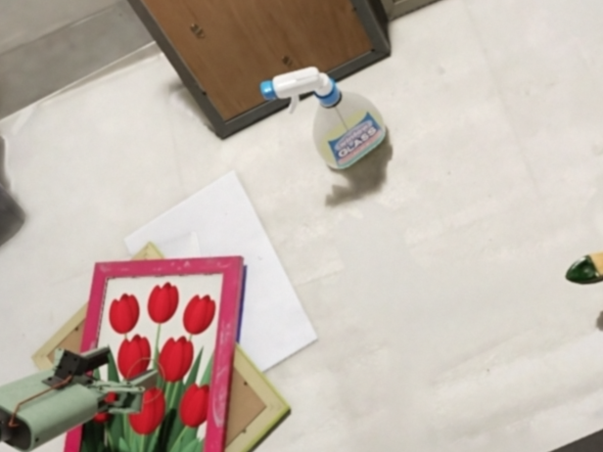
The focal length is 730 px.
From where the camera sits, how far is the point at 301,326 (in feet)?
3.426

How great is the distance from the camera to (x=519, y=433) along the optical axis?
0.889 metres

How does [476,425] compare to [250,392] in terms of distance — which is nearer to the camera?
[476,425]

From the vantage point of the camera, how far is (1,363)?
1.212 metres

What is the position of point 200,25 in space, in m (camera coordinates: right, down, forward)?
(-0.142, -0.287, 1.085)

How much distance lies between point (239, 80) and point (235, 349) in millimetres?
408

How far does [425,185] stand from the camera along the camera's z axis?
1051 millimetres

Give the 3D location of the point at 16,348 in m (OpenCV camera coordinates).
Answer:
(-0.441, 0.194, 1.211)

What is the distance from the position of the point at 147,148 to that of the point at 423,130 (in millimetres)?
467

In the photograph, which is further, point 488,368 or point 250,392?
point 250,392

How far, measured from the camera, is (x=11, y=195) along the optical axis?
132.4 centimetres

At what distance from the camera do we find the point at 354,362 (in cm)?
100.0

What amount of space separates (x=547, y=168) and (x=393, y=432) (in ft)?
1.379

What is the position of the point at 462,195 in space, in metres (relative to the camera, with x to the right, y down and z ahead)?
(0.230, -0.044, 1.024)

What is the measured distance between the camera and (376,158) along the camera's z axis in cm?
109.4

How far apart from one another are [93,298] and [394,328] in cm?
46.9

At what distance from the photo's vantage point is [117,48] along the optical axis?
1320 mm

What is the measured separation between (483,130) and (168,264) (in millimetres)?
507

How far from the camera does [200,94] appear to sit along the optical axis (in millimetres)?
1151

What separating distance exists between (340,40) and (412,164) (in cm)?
22.4
